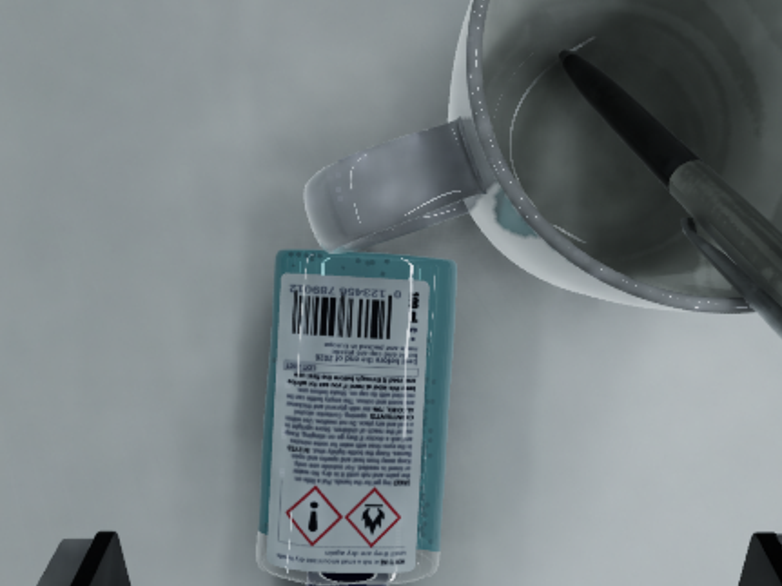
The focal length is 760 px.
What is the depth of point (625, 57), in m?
0.220
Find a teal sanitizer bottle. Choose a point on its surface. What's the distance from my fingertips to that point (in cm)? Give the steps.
Where the fingertips would meet: at (436, 510), depth ≈ 11.9 cm
Teal sanitizer bottle: at (356, 356), depth ≈ 19.4 cm
Forward = object depth - fingertip depth = 19.4 - 11.9 = 7.5 cm
Right of the fingertips ≈ -1.7 cm
Down from the fingertips ≈ -1.6 cm
Distance = √(forward² + right² + down²) = √(7.5² + (-1.7)² + (-1.6)²) = 7.9 cm
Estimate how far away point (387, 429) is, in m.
0.195
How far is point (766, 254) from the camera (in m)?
0.129
